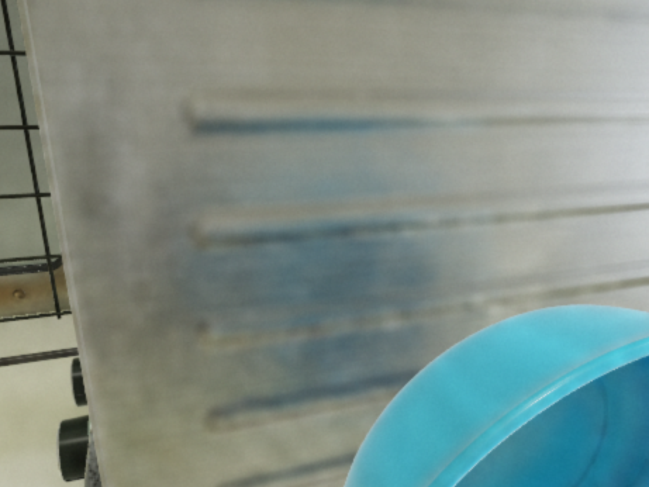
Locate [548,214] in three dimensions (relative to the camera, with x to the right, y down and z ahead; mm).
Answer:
(70, -9, 161)

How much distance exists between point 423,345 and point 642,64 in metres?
0.107

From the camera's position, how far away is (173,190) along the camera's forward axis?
0.121 metres

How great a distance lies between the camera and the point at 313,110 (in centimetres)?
12.5

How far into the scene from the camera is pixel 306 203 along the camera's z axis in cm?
13.3

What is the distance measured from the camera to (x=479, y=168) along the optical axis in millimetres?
148

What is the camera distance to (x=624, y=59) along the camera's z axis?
153 mm

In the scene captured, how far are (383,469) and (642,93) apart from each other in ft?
0.459

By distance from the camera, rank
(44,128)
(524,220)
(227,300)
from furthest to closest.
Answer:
(524,220)
(227,300)
(44,128)

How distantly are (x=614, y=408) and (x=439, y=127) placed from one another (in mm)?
91

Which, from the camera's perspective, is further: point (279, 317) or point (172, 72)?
point (279, 317)

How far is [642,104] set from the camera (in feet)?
0.521

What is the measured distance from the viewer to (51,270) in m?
0.220

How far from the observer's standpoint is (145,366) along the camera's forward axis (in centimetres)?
13.2

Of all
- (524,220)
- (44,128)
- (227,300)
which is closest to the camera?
(44,128)

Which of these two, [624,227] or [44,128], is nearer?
[44,128]

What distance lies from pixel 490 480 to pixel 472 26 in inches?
4.70

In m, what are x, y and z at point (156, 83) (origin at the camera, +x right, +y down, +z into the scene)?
(-0.037, -0.035, 0.113)

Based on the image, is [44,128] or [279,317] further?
[279,317]

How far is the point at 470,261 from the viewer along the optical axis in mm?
157

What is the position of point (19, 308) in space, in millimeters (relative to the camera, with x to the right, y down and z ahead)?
(-178, 38, 290)

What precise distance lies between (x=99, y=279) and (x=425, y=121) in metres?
0.092

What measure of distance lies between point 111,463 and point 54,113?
0.094m
